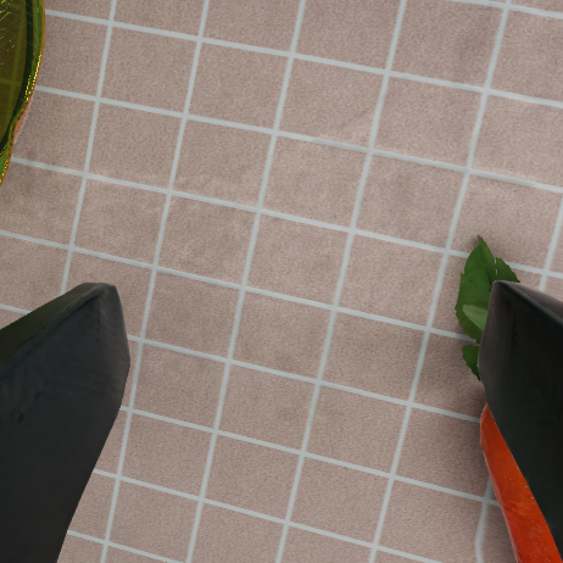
The spot at pixel column 57, row 260: less than 640 millimeters from camera? Answer yes or no.
Answer: yes
Estimate depth: the spot at pixel column 110, row 500.
Answer: Somewhere near 283 millimeters.
how far apart the spot at pixel column 88, row 522 and the spot at pixel column 110, row 500
Answer: approx 19 millimeters
